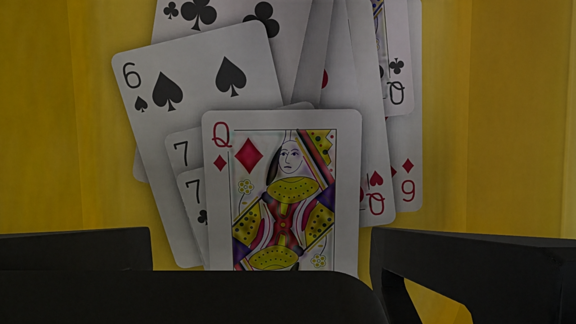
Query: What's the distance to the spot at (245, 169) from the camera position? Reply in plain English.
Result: Its depth is about 5.8 in.
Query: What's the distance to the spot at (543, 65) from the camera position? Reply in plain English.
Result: 4.4 in, roughly.
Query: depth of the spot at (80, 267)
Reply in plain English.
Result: 3.2 in.
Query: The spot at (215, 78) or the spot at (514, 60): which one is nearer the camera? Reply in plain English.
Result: It looks like the spot at (514, 60) is nearer.
